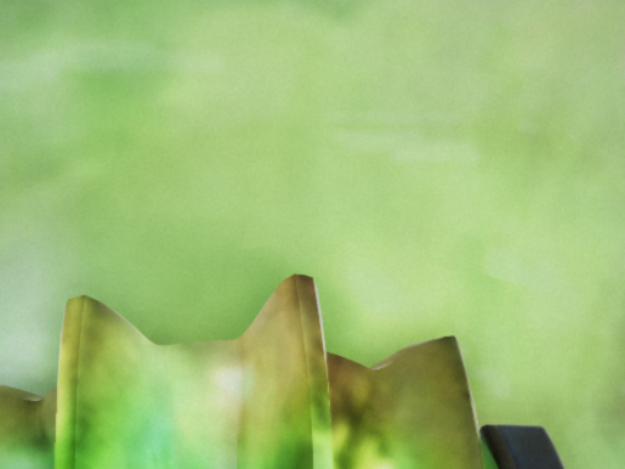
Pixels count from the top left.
[INFO] the spot at pixel (596, 160) distance from lens (cm): 14.3
[INFO] which farther the spot at pixel (380, 350) vs the spot at pixel (544, 137): spot at pixel (380, 350)
[INFO] the spot at pixel (495, 148) z-depth (cm): 14.7
